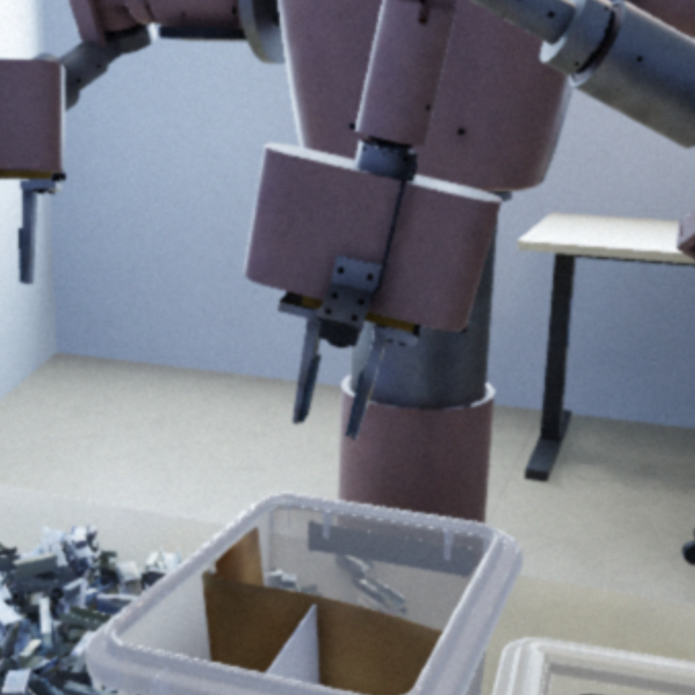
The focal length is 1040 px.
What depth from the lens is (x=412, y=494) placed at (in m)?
1.138

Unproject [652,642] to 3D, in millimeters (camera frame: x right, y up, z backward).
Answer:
(227, -219, -767)

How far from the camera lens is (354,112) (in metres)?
1.040

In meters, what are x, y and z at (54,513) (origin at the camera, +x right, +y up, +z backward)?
(-0.272, -0.154, -0.965)

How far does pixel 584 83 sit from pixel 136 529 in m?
0.552

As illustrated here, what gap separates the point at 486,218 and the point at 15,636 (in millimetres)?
426

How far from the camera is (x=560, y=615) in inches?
31.59

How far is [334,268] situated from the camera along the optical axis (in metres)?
0.629

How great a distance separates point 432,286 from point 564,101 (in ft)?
1.695

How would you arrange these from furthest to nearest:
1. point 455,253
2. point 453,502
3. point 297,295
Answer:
point 453,502 > point 297,295 > point 455,253

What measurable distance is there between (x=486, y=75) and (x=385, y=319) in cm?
44.4

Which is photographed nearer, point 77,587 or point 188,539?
point 77,587

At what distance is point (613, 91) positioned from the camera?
0.644 meters

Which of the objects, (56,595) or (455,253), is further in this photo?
(56,595)

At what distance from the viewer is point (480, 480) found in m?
1.173

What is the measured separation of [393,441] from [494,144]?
335mm

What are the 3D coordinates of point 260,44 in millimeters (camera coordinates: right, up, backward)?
(-93, 323, -1109)

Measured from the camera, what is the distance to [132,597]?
748 mm

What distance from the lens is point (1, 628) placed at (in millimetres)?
688

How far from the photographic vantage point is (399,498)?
1141 millimetres

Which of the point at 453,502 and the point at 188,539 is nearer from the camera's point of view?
the point at 188,539

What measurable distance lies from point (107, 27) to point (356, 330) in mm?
744

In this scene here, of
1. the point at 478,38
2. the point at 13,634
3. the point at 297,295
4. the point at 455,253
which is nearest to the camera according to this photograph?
the point at 455,253
